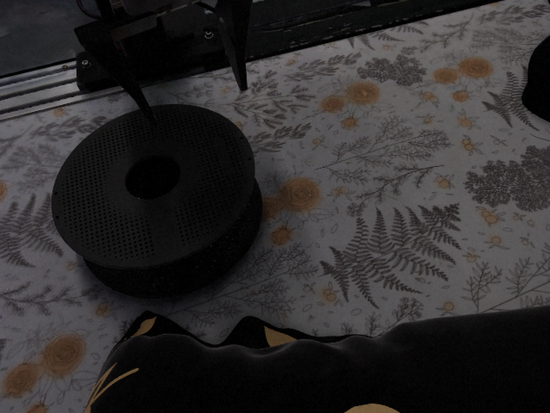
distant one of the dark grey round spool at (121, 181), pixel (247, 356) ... the dark grey round spool at (121, 181)
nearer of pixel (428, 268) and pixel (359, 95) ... pixel (428, 268)
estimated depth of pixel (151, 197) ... 22 inches
